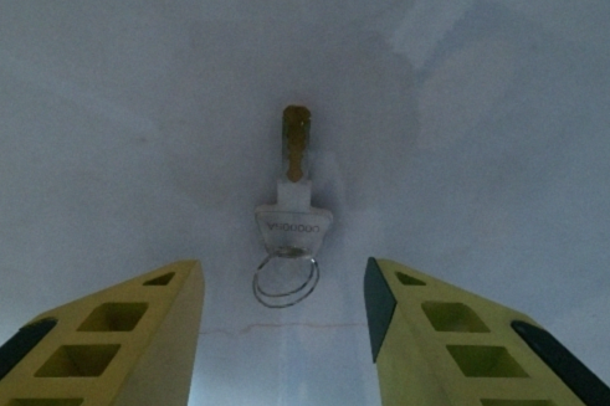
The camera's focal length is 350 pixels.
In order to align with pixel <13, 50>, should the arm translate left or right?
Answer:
Left for pixel <13, 50>.
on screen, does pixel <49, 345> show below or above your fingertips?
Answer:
In the photo, pixel <49, 345> is below the fingertips.
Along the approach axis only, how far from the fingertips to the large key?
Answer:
I'd say 9mm.
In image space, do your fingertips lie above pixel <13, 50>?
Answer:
No.
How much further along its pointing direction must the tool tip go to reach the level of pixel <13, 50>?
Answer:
12mm.
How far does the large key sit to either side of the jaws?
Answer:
Looks like 6mm to the right.
